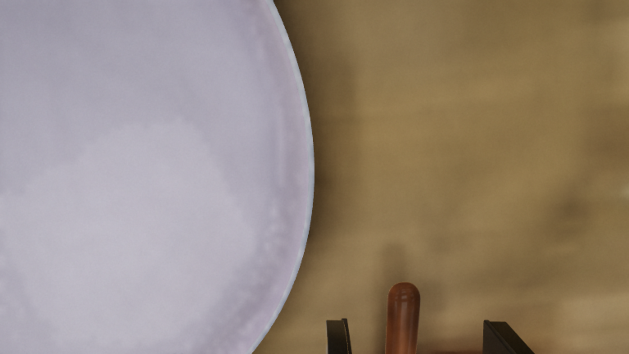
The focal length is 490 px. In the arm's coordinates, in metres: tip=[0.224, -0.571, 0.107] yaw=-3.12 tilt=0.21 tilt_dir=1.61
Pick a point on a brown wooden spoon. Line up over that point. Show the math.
Brown wooden spoon: pixel (402, 301)
Going straight down, the gripper lands at: (402, 311)
Gap right in the image ≈ 0.000 m
Gap up in the image ≈ 0.004 m
Image right, in the arm's axes = (cos(yaw), sin(yaw)) = (cos(-3.12), sin(-3.12)) = (-1.000, -0.022)
Image up, in the arm's axes = (-sin(yaw), cos(yaw)) = (0.022, -1.000)
Move = gap right · image right + gap up · image up = 0.000 · (-1.000, -0.022) + 0.004 · (0.022, -1.000) = (0.000, -0.004) m
Target = tip + move = (0.224, -0.571) + (0.000, -0.004) = (0.224, -0.575) m
Length of the move = √(0.000² + (-0.004)²) = 0.004 m
Already lined up (within 0.02 m)? 0.004 < 0.02, so yes
